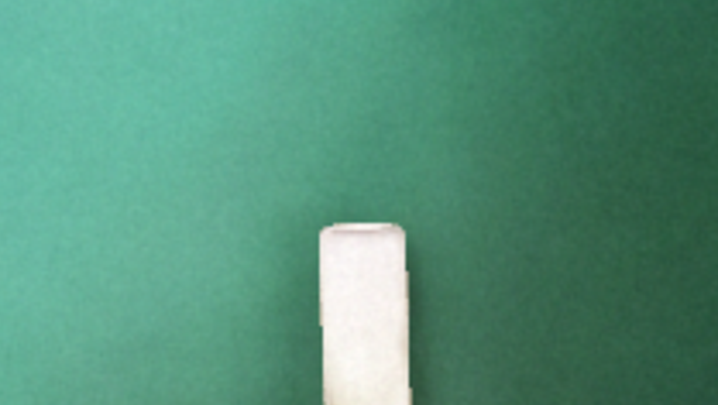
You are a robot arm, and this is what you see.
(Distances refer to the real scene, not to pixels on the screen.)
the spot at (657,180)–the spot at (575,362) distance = 1.4 cm.
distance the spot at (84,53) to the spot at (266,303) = 2.1 cm.
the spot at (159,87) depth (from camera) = 11.5 cm.
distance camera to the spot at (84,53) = 11.5 cm.
